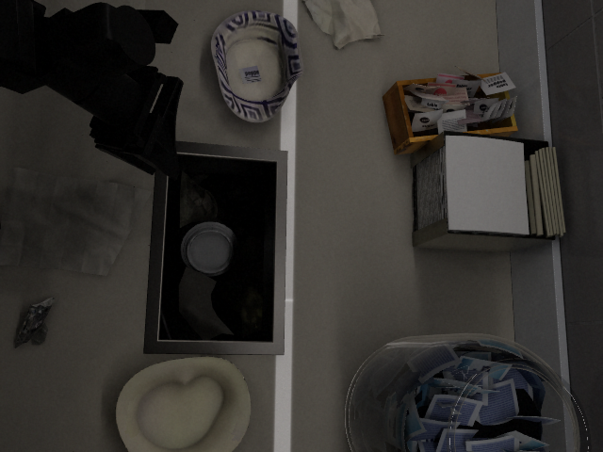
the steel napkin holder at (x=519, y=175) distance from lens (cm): 83
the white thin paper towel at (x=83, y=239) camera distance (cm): 78
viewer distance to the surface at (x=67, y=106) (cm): 82
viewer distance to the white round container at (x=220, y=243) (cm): 100
